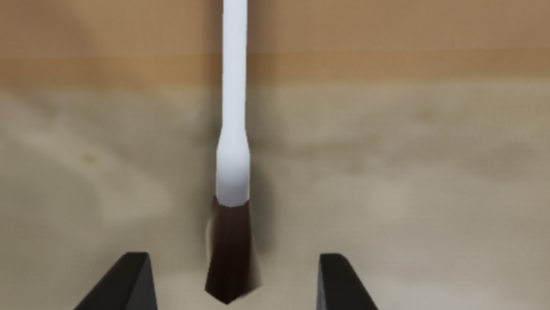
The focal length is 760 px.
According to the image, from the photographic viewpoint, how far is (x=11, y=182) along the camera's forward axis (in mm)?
103

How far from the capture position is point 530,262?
0.367 ft

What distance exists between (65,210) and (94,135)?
14mm

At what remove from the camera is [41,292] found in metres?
0.116

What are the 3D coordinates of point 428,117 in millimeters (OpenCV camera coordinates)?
(19, -5, 96)

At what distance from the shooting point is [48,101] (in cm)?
9.5

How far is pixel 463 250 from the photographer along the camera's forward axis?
0.362ft

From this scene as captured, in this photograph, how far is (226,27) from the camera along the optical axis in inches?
3.34

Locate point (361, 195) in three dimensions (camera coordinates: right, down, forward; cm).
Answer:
(1.2, 0.6, 10.4)

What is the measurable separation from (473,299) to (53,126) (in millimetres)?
67

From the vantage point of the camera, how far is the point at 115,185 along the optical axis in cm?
10.3

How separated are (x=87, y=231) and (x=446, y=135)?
52 millimetres

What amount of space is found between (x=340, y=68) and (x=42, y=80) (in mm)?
37

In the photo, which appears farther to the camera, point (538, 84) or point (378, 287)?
point (378, 287)

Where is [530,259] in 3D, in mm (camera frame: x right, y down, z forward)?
(38, 15, 111)

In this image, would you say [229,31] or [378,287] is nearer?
[229,31]

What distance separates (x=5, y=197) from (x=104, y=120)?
0.066 feet

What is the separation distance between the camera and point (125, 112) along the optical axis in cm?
9.6

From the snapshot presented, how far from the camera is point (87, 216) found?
0.349ft

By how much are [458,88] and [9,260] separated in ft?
0.225

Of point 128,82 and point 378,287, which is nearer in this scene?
point 128,82
